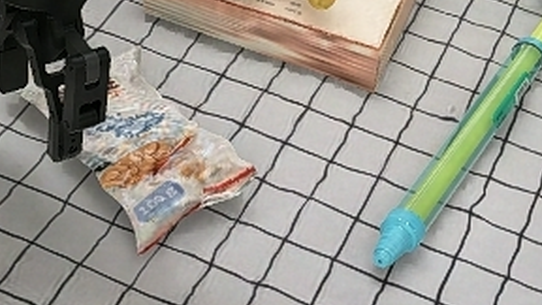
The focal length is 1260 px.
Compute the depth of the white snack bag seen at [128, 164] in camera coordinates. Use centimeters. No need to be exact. 88 centimetres.
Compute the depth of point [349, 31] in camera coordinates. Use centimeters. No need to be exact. 100 centimetres.
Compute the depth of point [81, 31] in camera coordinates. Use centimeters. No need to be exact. 76 centimetres.
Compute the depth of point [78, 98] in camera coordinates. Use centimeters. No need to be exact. 76 centimetres.
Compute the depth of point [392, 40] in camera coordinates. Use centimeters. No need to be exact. 104 centimetres.
